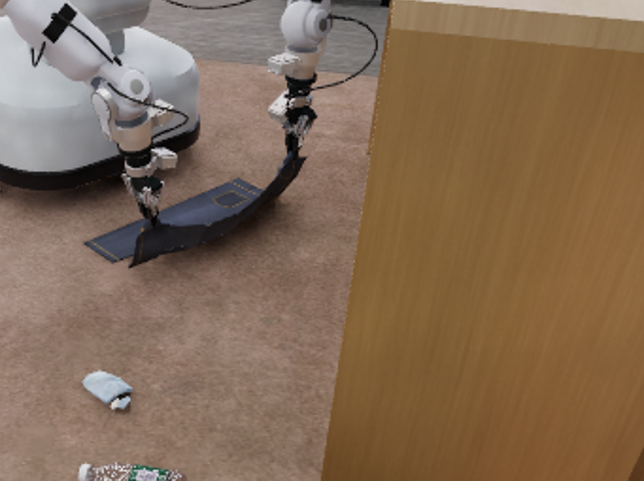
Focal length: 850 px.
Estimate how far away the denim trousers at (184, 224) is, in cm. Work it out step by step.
True span: about 50.3 cm
Opposite edges: (105, 259), (296, 176)
Apparent span = sqrt((296 - 105)^2 + (259 - 176)^2) = 208 px
Distance from the camera = focal length * true span / apparent span = 850 * 50.3 / 208 = 205.6 cm
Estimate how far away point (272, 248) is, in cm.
193.3
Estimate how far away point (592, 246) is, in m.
0.921
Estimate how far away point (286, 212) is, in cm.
206.6
